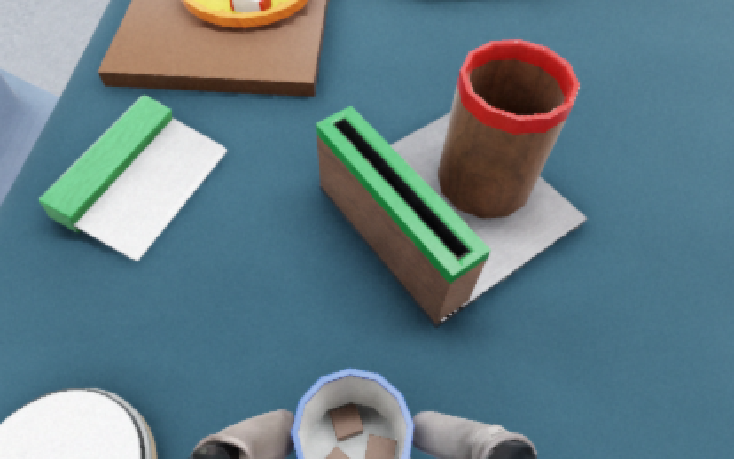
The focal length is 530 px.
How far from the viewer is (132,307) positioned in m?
0.297

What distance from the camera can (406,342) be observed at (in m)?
0.291

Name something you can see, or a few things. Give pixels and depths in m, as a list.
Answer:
- caddy (437, 213): 0.261 m
- cutter (101, 206): 0.319 m
- round tin (149, 452): 0.245 m
- chocolate (348, 415): 0.232 m

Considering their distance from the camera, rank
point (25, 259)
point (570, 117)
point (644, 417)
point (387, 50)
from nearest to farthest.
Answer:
point (644, 417)
point (25, 259)
point (570, 117)
point (387, 50)

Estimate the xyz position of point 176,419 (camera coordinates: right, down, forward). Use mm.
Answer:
(-95, 94, 266)

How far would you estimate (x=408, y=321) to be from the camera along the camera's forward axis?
0.297 metres

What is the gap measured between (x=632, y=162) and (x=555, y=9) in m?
0.166

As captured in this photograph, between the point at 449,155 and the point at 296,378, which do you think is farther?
the point at 449,155

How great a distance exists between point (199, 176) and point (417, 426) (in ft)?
0.715

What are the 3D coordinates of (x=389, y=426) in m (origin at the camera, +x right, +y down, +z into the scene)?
(0.010, 0.086, 0.237)

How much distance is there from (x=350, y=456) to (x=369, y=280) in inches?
4.12

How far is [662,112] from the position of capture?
38.8 cm

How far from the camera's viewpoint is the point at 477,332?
295 millimetres

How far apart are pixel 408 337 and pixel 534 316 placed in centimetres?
7.2

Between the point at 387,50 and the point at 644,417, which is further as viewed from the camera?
the point at 387,50

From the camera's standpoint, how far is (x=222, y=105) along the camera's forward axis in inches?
15.01

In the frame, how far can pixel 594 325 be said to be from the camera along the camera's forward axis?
0.982 feet

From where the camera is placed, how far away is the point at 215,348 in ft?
0.939
